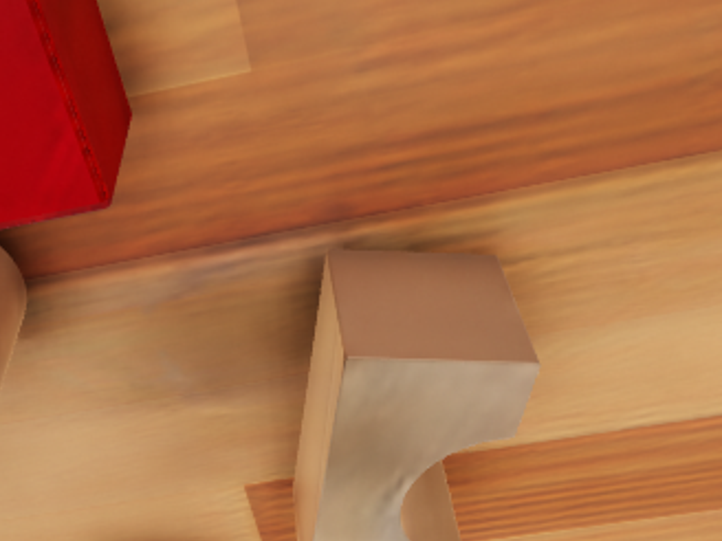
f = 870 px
Tell me how far into the scene the spot at (509, 447) sits, measured from the camera. I need it in centimeters. Leave out the unit. 18.4
Tell me how far into the scene the wooden arch block at (412, 350) sits, measured from the camera. I need it in centimeters. Leave out the unit. 13.0
Tell me how far into the scene the spot at (91, 86) sits, measured from the camera. I need it in centimeters. Leave out the unit. 11.0
